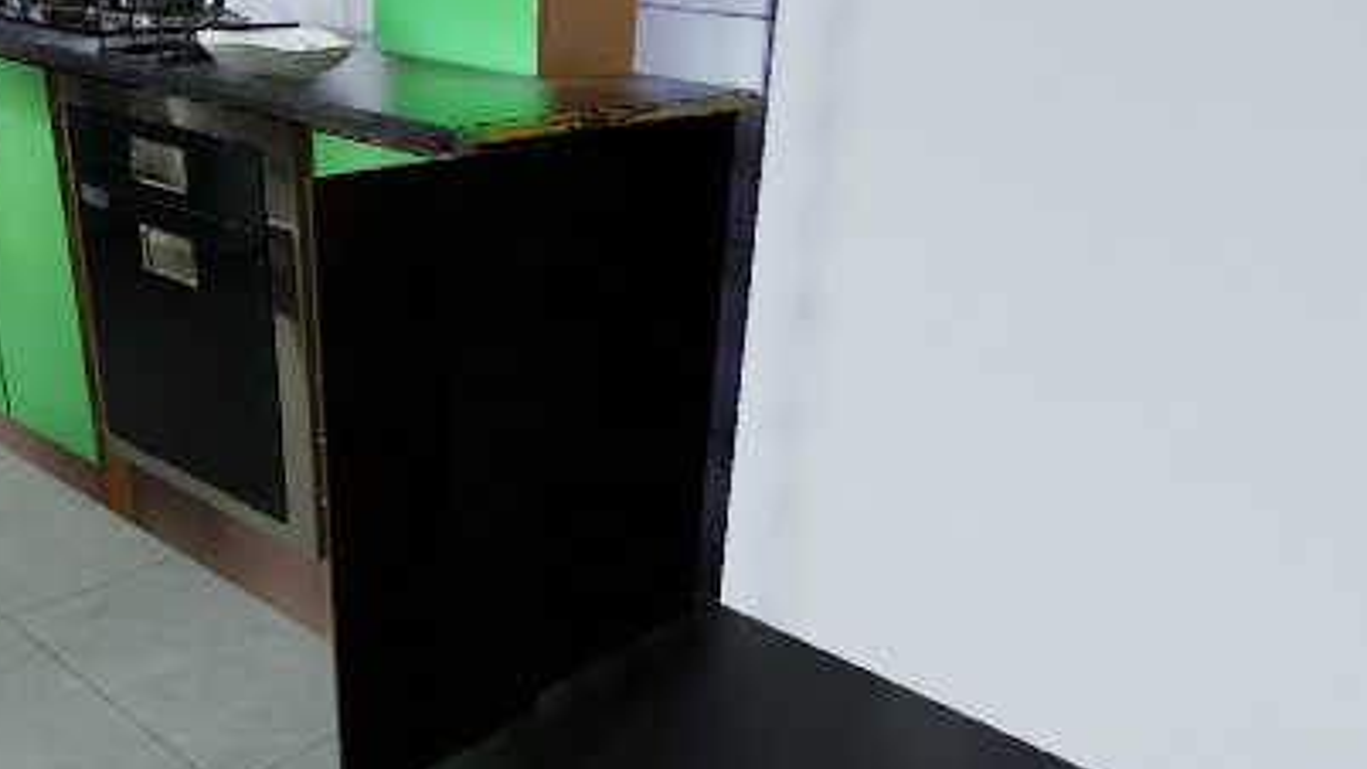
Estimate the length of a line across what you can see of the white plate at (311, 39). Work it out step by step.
True size ≈ 18.3 cm
Opposite edges: (204, 40), (346, 40)
Size in the image = 346 - 204 = 142 px
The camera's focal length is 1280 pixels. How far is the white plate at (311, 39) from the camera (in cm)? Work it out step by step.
Depth = focal length * true size / size in the image = 1280 * 18.3 / 142 = 165.0 cm
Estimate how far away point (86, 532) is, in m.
2.265
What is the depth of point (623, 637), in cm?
199.2
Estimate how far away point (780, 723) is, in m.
1.831
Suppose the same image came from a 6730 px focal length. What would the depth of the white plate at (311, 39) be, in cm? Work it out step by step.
Depth = focal length * true size / size in the image = 6730 * 18.3 / 142 = 867.3 cm
